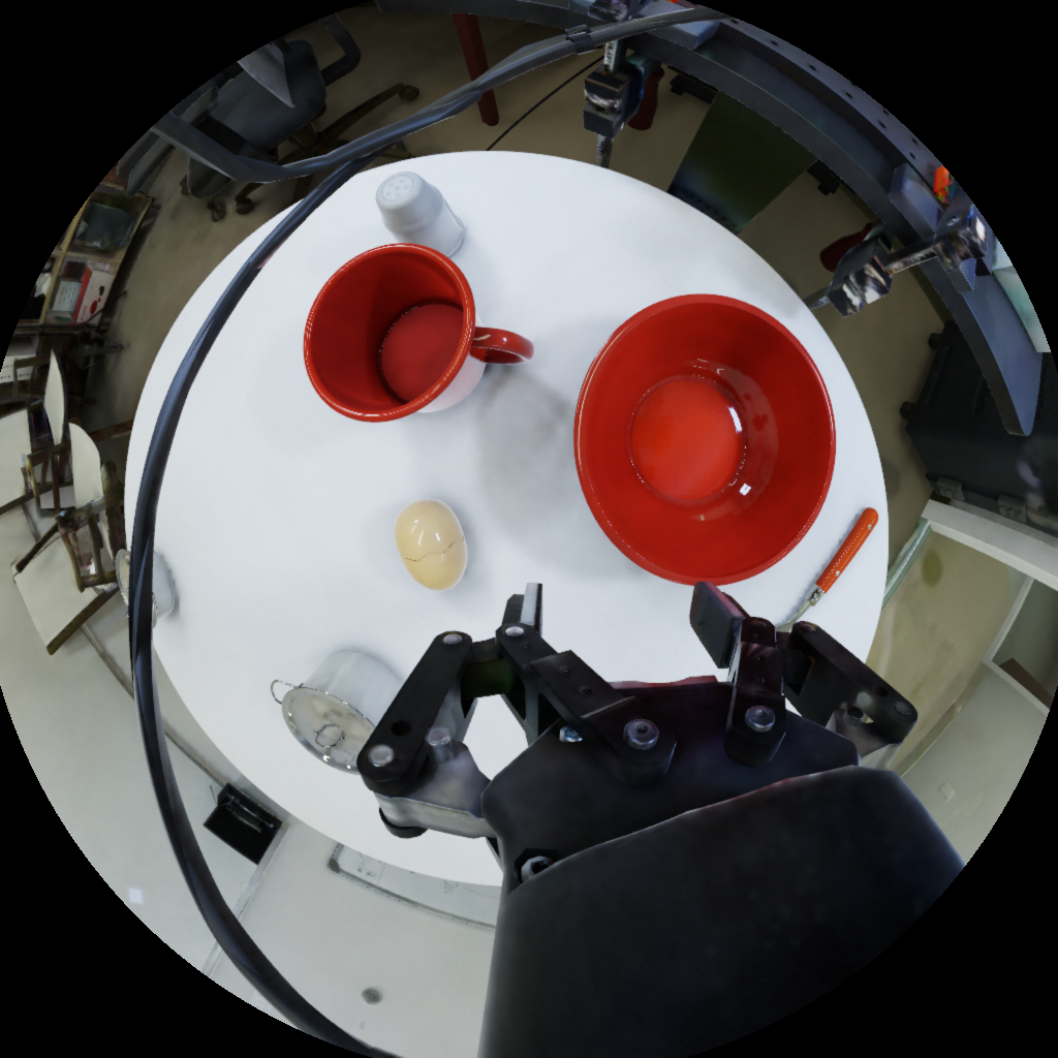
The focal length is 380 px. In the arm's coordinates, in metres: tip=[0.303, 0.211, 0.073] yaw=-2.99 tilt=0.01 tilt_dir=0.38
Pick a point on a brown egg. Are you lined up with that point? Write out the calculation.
Brown egg: at (427, 521)
Going straight down, the gripper lands at: (594, 533)
Gap right in the picture ~ -0.102 m
Gap up in the picture ~ 0.019 m
Picture right, in the arm's axes = (cos(yaw), sin(yaw)) = (cos(-2.99), sin(-2.99)) = (-0.989, -0.151)
Picture up, in the arm's axes = (-sin(yaw), cos(yaw)) = (0.151, -0.989)
Move = gap right * picture right + gap up * picture up = -0.102 * (-0.989, -0.151) + 0.019 * (0.151, -0.989) = (0.104, -0.003) m
Target = tip + move = (0.303, 0.211) + (0.104, -0.003) = (0.407, 0.208) m
Length of the move = sqrt(0.104**2 + (-0.003)**2) = 0.104 m
Lined up (within 0.02 m)? 0.104 >= 0.02, so no
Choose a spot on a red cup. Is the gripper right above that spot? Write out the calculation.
Red cup: at (418, 302)
Going straight down, the gripper lands at: (594, 533)
Gap right in the picture ~ -0.117 m
Gap up in the picture ~ 0.161 m
Picture right, in the arm's axes = (cos(yaw), sin(yaw)) = (cos(-2.99), sin(-2.99)) = (-0.989, -0.151)
Picture up, in the arm's axes = (-sin(yaw), cos(yaw)) = (0.151, -0.989)
Move = gap right * picture right + gap up * picture up = -0.117 * (-0.989, -0.151) + 0.161 * (0.151, -0.989) = (0.140, -0.142) m
Target = tip + move = (0.303, 0.211) + (0.140, -0.142) = (0.443, 0.069) m
Length of the move = sqrt(0.140**2 + (-0.142)**2) = 0.199 m
Lined up (within 0.02 m)? 0.199 >= 0.02, so no
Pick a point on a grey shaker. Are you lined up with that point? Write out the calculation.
Grey shaker: at (429, 211)
Going straight down, the gripper lands at: (594, 533)
Gap right in the picture ~ -0.096 m
Gap up in the picture ~ 0.202 m
Picture right, in the arm's axes = (cos(yaw), sin(yaw)) = (cos(-2.99), sin(-2.99)) = (-0.989, -0.151)
Picture up, in the arm's axes = (-sin(yaw), cos(yaw)) = (0.151, -0.989)
Move = gap right * picture right + gap up * picture up = -0.096 * (-0.989, -0.151) + 0.202 * (0.151, -0.989) = (0.125, -0.185) m
Target = tip + move = (0.303, 0.211) + (0.125, -0.185) = (0.428, 0.026) m
Length of the move = sqrt(0.125**2 + (-0.185)**2) = 0.223 m
Lined up (within 0.02 m)? 0.223 >= 0.02, so no
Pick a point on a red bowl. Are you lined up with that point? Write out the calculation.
Red bowl: at (729, 500)
Going straight down, the gripper lands at: (594, 533)
Gap right in the picture ~ 0.094 m
Gap up in the picture ~ 0.027 m
Picture right, in the arm's axes = (cos(yaw), sin(yaw)) = (cos(-2.99), sin(-2.99)) = (-0.989, -0.151)
Picture up, in the arm's axes = (-sin(yaw), cos(yaw)) = (0.151, -0.989)
Move = gap right * picture right + gap up * picture up = 0.094 * (-0.989, -0.151) + 0.027 * (0.151, -0.989) = (-0.089, -0.041) m
Target = tip + move = (0.303, 0.211) + (-0.089, -0.041) = (0.214, 0.170) m
Length of the move = sqrt((-0.089)**2 + (-0.041)**2) = 0.098 m
Lined up (within 0.02 m)? 0.098 >= 0.02, so no
